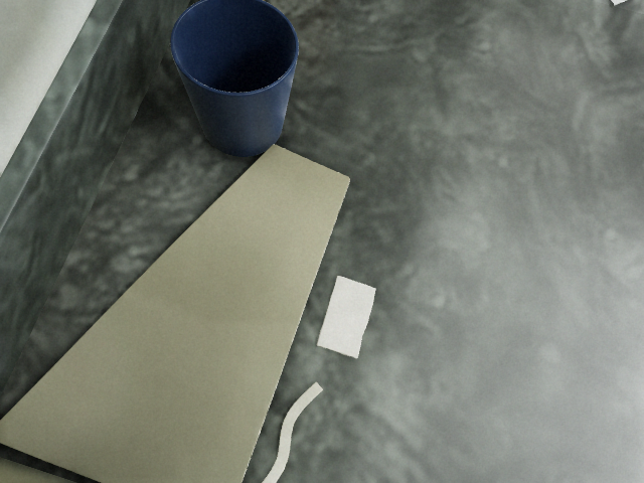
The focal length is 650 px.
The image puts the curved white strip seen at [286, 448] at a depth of 46 centimeters.
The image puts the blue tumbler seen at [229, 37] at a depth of 50 centimeters.
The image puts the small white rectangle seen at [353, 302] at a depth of 50 centimeters.
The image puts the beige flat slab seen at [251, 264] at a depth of 50 centimeters.
